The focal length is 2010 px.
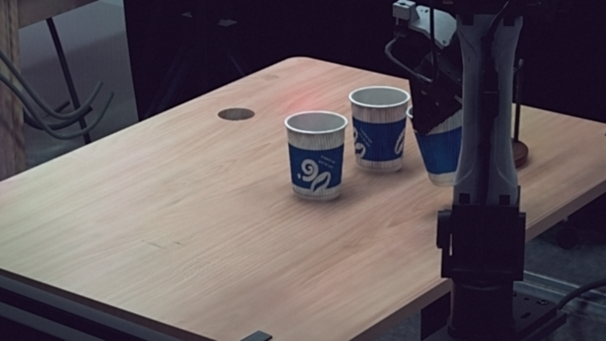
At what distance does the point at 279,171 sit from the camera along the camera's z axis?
2494 millimetres

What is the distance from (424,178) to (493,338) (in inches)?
19.47

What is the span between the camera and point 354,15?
156.25 inches

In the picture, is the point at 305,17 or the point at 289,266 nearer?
the point at 289,266

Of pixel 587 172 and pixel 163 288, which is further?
pixel 587 172

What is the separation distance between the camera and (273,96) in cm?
276.0

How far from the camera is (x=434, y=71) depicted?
2.14 metres

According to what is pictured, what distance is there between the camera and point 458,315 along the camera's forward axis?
6.594 feet

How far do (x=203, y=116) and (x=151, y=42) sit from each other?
1.23m

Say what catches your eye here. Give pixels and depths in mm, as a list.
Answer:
- paper cup (384, 126): 2456 mm
- brown round cup holder (519, 158): 2493 mm

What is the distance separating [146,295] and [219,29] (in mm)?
1670

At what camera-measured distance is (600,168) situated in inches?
98.26

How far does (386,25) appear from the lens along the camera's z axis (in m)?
3.89

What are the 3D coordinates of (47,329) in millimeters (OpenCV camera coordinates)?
(-143, 89, 1127)

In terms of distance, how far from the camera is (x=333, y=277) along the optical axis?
2.20m

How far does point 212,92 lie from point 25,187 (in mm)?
410

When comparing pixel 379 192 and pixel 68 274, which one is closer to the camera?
pixel 68 274

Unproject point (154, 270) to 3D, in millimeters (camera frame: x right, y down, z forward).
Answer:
(-164, 110, 2219)
